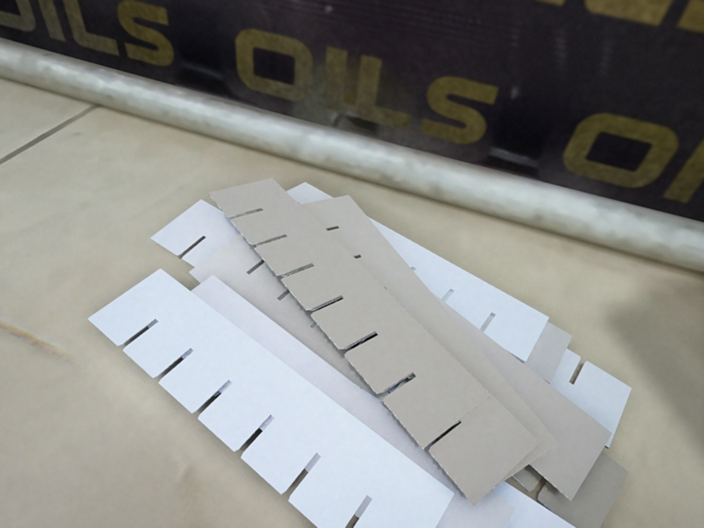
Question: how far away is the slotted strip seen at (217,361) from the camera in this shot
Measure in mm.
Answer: Approx. 166 millimeters

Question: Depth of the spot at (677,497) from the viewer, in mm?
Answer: Approx. 161 millimeters

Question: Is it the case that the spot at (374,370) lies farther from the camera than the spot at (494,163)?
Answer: No

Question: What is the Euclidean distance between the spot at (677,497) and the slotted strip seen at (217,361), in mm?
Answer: Approx. 171 millimeters

